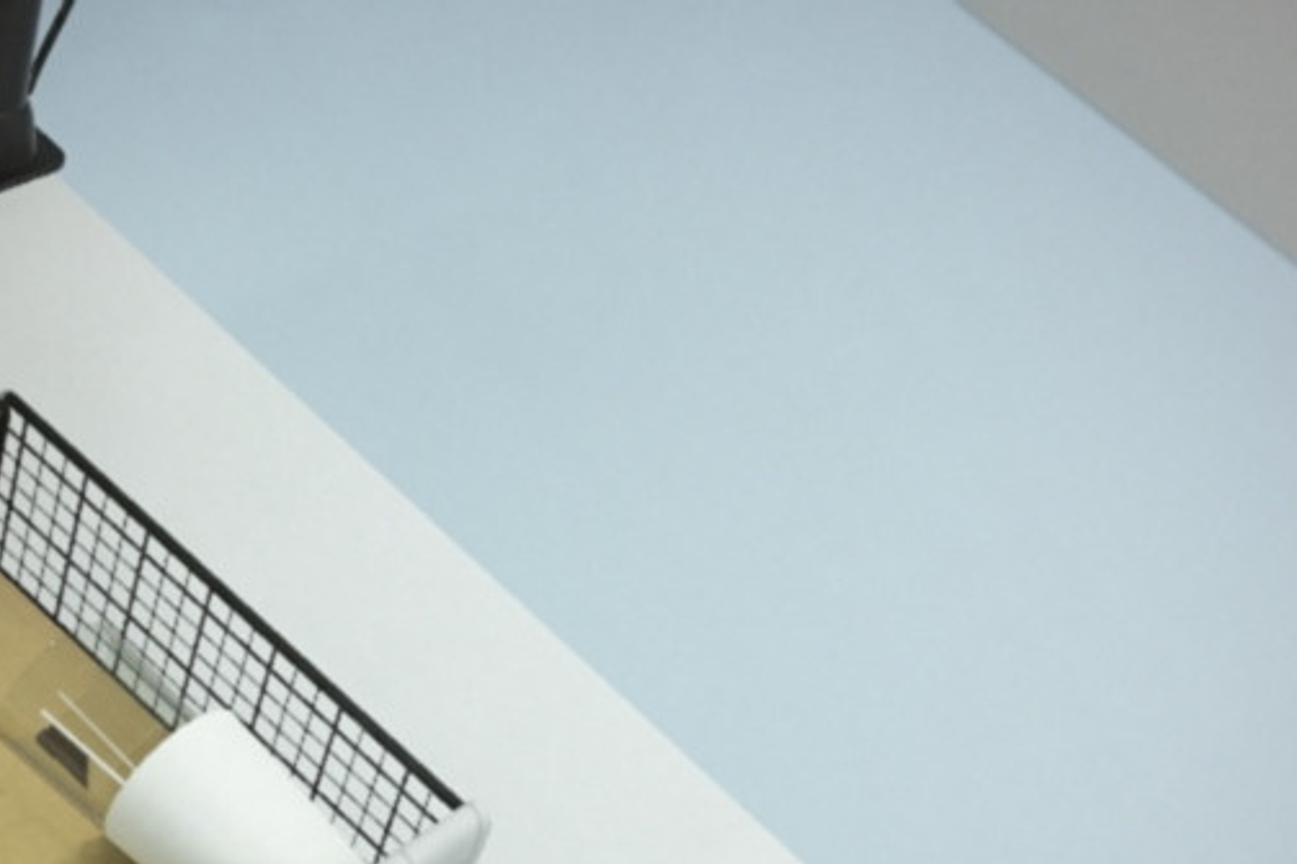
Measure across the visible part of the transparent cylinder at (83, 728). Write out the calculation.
Actual span ≈ 6.3 cm
Edge pixels: (41, 776), (144, 660)
Apparent span = √((144 - 41)² + (776 - 660)²) = 155 px
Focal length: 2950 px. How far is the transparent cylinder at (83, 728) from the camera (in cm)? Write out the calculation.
Depth = focal length × actual span / apparent span = 2950 × 6.3 / 155 = 119.9 cm
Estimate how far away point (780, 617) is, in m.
2.775
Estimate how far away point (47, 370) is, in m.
1.643
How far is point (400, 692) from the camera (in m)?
1.543
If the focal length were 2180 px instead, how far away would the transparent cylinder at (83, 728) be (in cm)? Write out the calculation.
Depth = focal length × actual span / apparent span = 2180 × 6.3 / 155 = 88.6 cm
